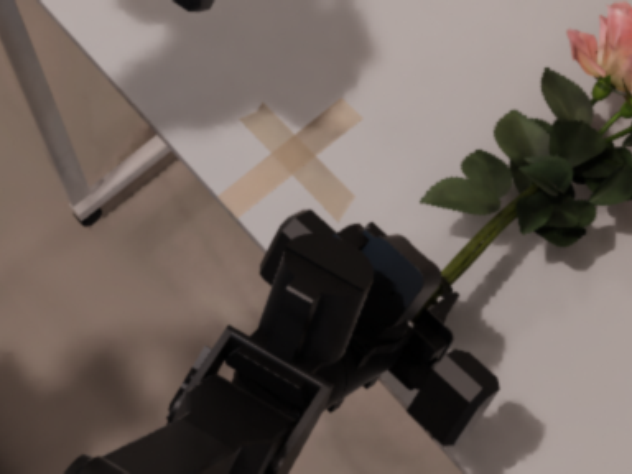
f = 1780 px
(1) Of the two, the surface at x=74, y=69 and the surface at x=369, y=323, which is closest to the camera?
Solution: The surface at x=369, y=323.
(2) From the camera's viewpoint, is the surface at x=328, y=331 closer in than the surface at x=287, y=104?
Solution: Yes.
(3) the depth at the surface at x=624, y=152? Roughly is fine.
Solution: 1.3m.
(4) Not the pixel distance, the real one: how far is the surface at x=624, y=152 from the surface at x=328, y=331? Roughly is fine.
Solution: 0.4m.
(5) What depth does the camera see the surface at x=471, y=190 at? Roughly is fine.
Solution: 1.3m.
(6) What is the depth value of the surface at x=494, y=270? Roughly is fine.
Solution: 1.3m.
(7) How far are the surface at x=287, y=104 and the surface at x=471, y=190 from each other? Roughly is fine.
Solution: 0.2m.
